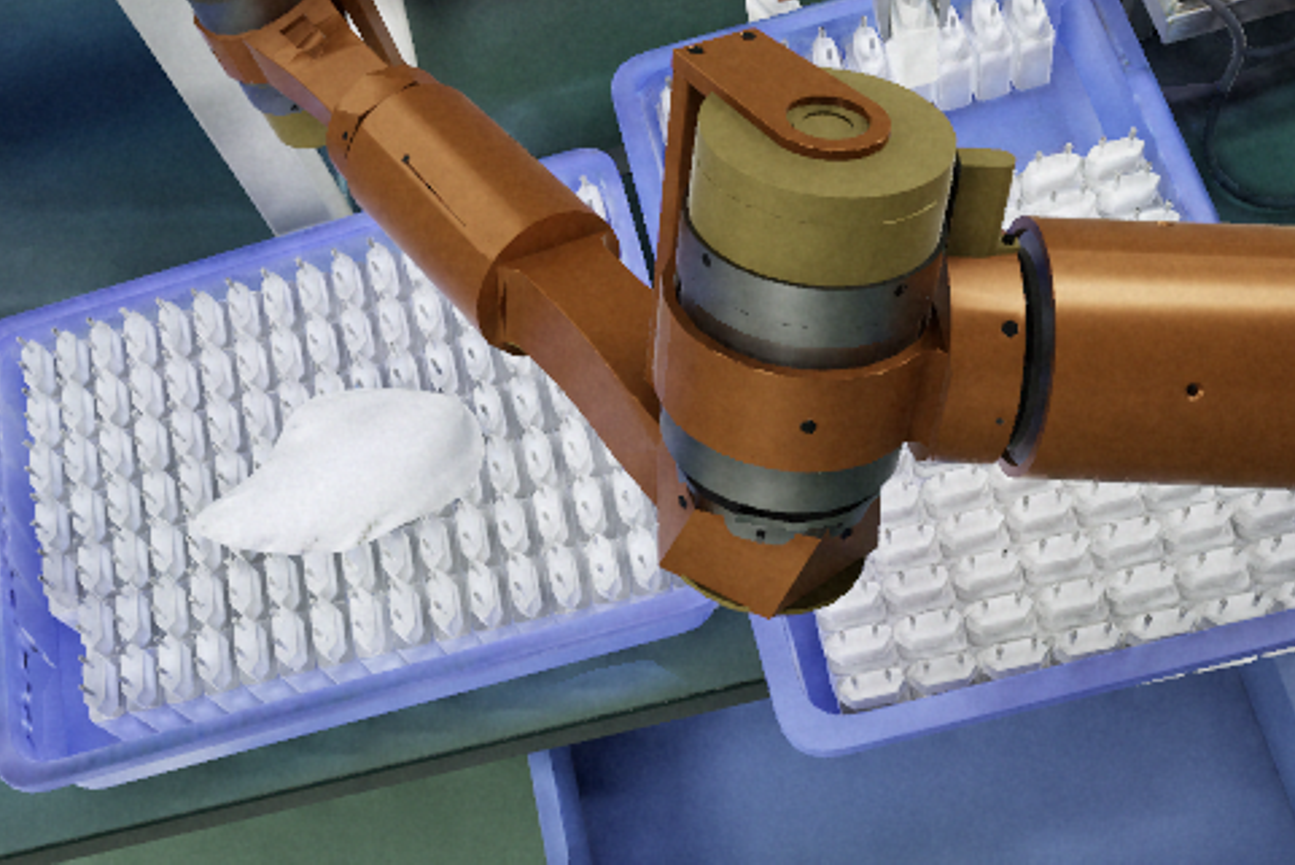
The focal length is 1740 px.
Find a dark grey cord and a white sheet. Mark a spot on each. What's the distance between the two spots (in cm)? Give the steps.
Dark grey cord: pixel (1239, 33), depth ≈ 104.3 cm
White sheet: pixel (343, 440), depth ≈ 105.2 cm
Offset across the image ≈ 59.1 cm
Depth offset = 105.2 − 104.3 = 0.9 cm
Distance = √(offset across the image² + depth offset²) = √(59.1² + 0.9²) = 59.1 cm
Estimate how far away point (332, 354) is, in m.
1.135
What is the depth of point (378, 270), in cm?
113.6
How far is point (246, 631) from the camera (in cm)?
105.3
